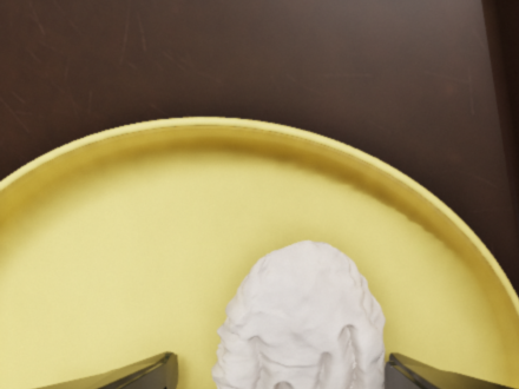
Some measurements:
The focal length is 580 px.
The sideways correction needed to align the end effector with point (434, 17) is 1.7 in to the right.
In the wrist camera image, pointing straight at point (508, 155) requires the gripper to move up.
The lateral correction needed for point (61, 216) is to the left.
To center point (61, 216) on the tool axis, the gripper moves 2.4 in to the left and 1.8 in up.
